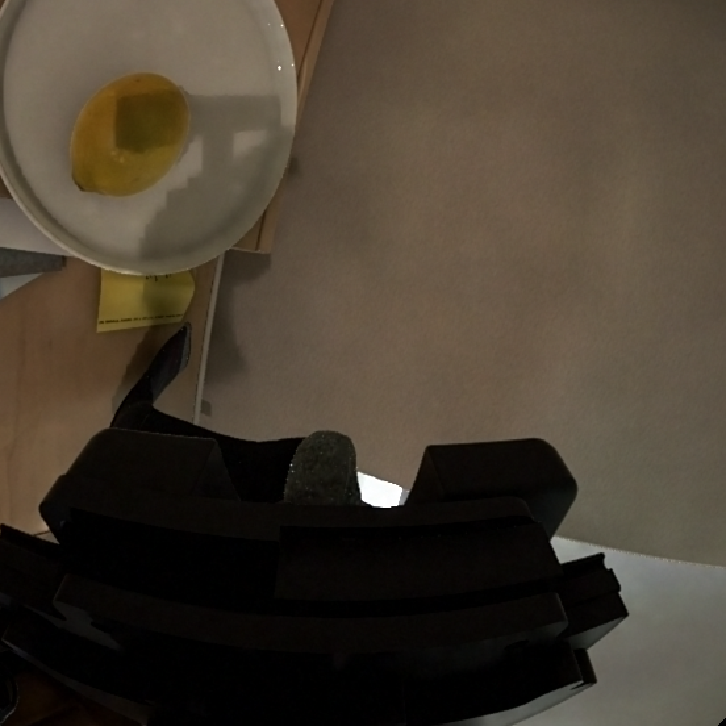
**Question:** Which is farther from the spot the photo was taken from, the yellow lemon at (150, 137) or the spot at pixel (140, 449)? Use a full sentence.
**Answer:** As for the yellow lemon at (150, 137) and the spot at pixel (140, 449), the farther away is the yellow lemon at (150, 137).

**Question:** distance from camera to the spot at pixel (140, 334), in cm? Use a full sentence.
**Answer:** The estimated depth of the spot at pixel (140, 334) from the camera is 28.5 cm.

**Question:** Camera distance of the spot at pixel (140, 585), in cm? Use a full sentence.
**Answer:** The spot at pixel (140, 585) lies at roughly 3.4 cm from the camera.

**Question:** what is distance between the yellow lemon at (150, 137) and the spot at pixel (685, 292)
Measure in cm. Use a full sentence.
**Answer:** A string stretched from the yellow lemon at (150, 137) to the spot at pixel (685, 292) would measure 44.6 cm.

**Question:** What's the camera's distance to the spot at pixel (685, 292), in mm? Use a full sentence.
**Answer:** The distance from the camera to the spot at pixel (685, 292) is 285 mm.

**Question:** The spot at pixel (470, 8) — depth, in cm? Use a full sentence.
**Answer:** The z-distance from the camera to the spot at pixel (470, 8) is 32.7 cm.

